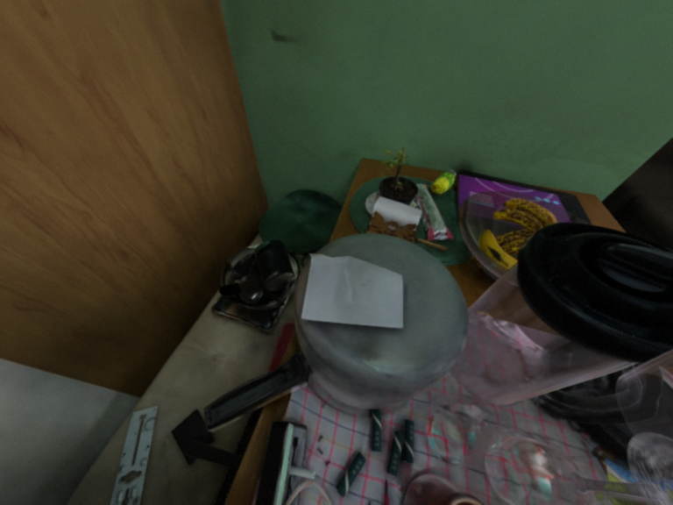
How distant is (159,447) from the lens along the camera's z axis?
0.527 meters

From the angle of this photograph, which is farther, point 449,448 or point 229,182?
point 229,182

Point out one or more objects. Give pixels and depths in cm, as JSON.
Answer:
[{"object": "clear blender jug", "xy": [509, 357], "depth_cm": 27.1}, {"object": "dark cylindrical container", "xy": [272, 259], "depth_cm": 68.9}, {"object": "white paper sheet", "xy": [354, 296], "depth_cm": 26.6}]

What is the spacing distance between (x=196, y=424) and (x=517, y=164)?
3.885 ft

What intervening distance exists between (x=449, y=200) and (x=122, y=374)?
1034mm

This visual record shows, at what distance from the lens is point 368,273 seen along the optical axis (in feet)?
0.901

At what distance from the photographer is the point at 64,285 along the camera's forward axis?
0.445m

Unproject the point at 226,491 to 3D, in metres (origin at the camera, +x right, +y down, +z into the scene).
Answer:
(-0.224, 0.487, 0.470)

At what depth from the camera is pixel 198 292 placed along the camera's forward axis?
0.819m

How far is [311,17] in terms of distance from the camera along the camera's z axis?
62.3cm

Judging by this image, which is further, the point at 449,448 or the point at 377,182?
the point at 377,182

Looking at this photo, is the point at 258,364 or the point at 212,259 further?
the point at 212,259

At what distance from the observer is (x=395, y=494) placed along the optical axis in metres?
0.290

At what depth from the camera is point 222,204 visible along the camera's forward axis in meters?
0.842

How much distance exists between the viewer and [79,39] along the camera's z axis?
393 mm

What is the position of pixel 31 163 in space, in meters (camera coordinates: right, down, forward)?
(-0.490, -0.143, 0.371)

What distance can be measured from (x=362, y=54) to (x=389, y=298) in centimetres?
72.6

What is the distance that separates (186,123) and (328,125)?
435 millimetres
